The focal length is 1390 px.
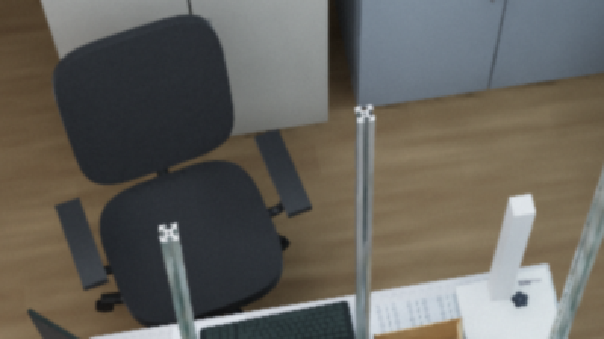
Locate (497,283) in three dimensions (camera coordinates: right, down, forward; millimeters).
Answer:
(488, 285, 3450)

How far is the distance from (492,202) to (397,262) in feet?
1.262

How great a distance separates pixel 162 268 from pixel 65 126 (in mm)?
513

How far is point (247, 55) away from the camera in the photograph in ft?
13.813

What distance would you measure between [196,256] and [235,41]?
0.665 meters

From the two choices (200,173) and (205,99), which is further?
(200,173)

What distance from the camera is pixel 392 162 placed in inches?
181.63

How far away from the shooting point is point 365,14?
417.5 centimetres

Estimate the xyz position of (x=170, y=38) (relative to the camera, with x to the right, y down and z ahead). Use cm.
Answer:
(-33.8, -33.6, 358.2)

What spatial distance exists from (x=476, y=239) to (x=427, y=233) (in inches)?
6.20

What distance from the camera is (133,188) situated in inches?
159.18

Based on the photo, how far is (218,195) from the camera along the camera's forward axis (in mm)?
4026

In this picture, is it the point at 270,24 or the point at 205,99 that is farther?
the point at 270,24

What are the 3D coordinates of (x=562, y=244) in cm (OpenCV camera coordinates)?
(84.0, 24.2, 446.1)

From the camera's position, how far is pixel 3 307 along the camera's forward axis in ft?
14.409

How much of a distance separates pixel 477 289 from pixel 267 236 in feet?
2.255

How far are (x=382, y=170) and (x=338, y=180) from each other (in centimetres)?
15.1

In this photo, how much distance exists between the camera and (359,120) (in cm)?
238.1

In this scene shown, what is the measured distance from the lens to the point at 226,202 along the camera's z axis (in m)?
4.017

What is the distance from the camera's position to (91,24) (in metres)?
3.946
